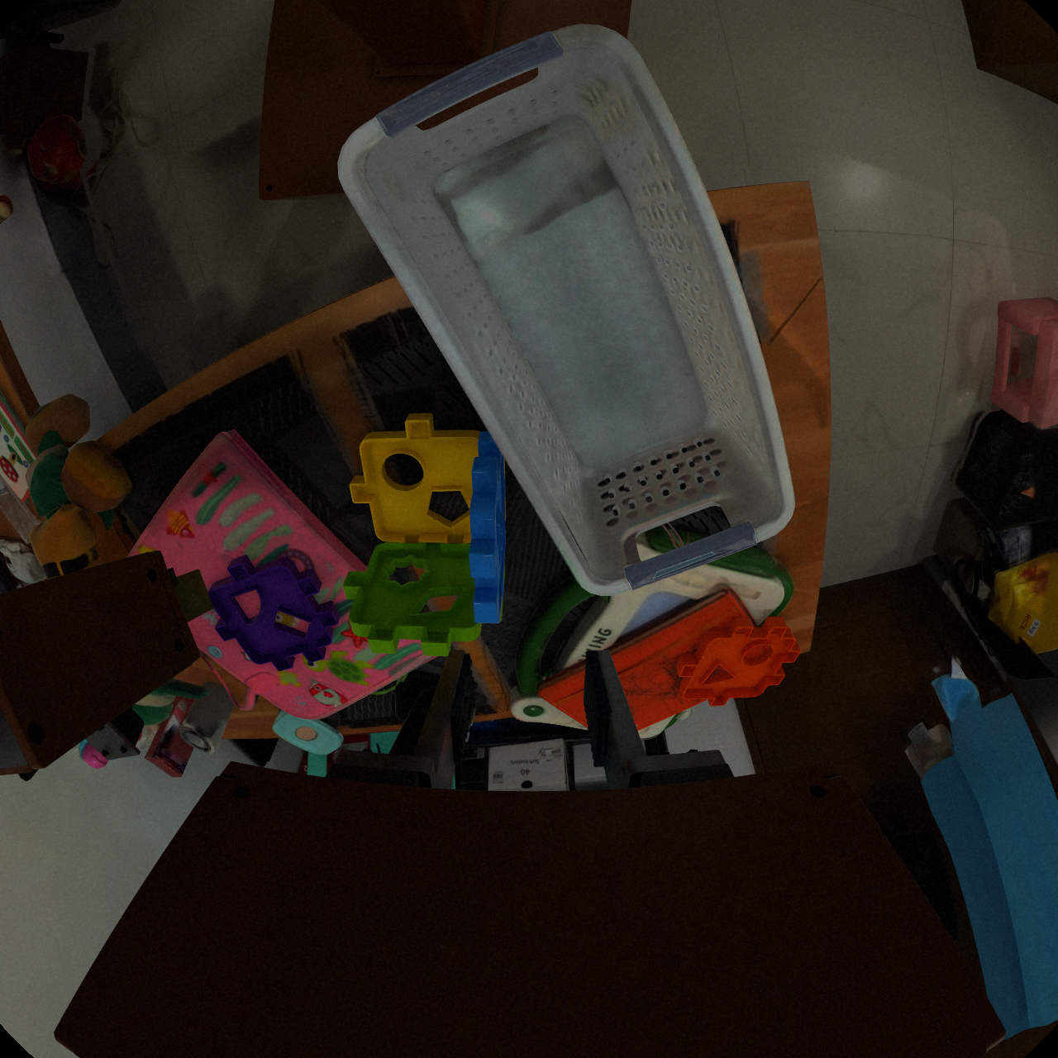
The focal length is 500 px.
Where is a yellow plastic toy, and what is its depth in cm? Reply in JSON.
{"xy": [430, 540], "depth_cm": 40.2}
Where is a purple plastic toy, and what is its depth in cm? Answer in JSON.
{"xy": [278, 595], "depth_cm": 40.5}
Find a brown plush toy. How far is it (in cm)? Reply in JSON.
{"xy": [92, 478], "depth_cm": 32.9}
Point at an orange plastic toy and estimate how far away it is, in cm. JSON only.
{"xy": [741, 684], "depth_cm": 47.1}
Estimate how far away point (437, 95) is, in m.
0.14
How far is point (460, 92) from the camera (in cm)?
13.9
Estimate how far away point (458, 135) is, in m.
0.19
